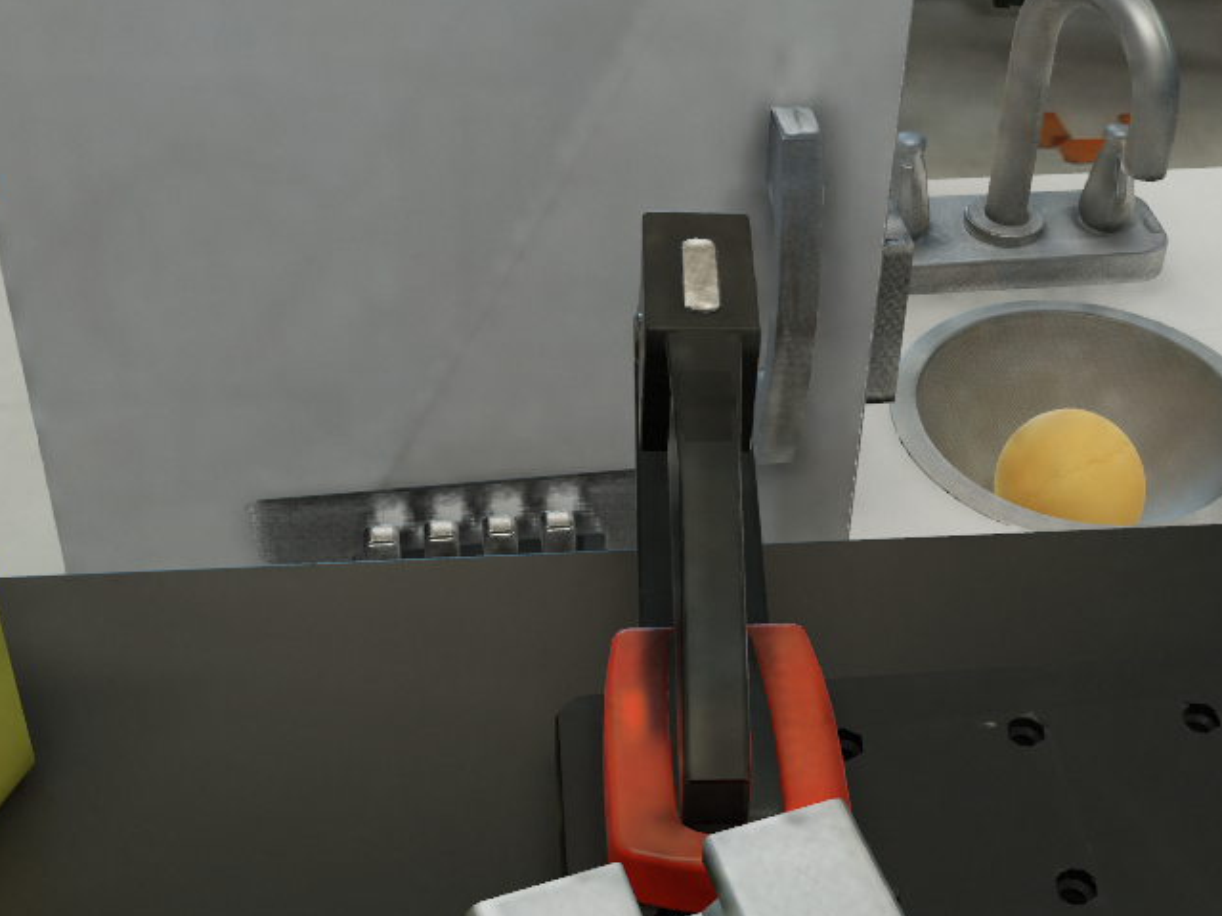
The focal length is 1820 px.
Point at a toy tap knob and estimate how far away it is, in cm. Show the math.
Pixel: (1102, 192)
Opposite edges: (1106, 126), (1106, 233)
Span in the image = 233 − 126 = 107 px
Real span ≈ 5.1 cm
Distance from the camera = focal length × real span ÷ span in the image = 1820 × 5.1 ÷ 107 = 86.7 cm
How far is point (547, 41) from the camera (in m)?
0.498
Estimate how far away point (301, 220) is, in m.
0.514
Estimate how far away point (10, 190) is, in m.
0.490
